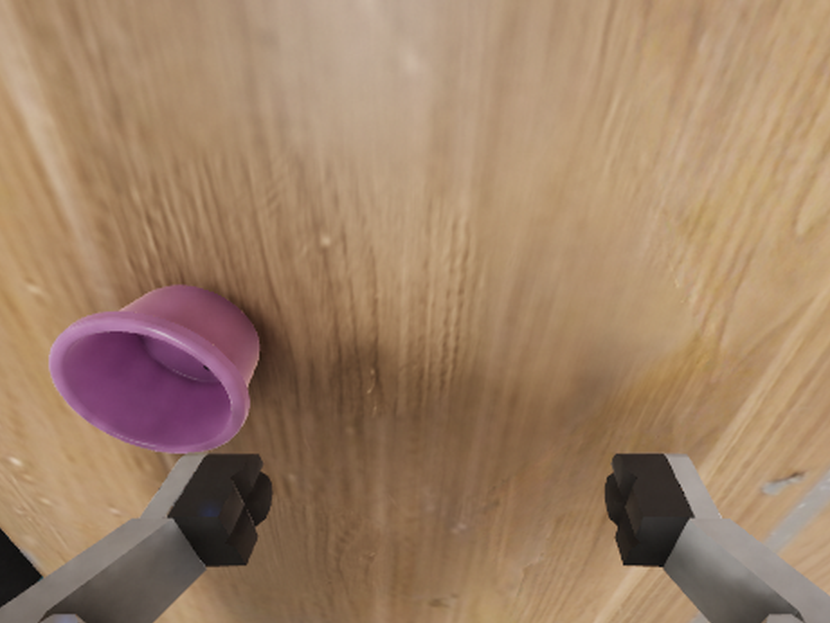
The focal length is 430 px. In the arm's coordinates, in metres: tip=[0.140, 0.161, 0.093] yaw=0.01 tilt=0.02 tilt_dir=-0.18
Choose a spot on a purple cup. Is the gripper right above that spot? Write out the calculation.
Purple cup: at (146, 359)
Where the gripper would land: (444, 295)
Gap right in the picture ≈ -0.119 m
Gap up in the picture ≈ -0.024 m
Picture right, in the arm's axes = (cos(yaw), sin(yaw)) = (cos(0.01), sin(0.01)) = (1.000, 0.010)
Picture up, in the arm's axes = (-sin(yaw), cos(yaw)) = (-0.010, 1.000)
Move = gap right · picture right + gap up · picture up = -0.119 · (1.000, 0.010) + (-0.024) · (-0.010, 1.000) = (-0.119, -0.025) m
New position = tip + move = (0.140, 0.161) + (-0.119, -0.025) = (0.021, 0.136) m
Length of the move = √((-0.119)² + (-0.025)²) = 0.122 m
Lined up (within 0.02 m)? 0.122 ≥ 0.02, so no
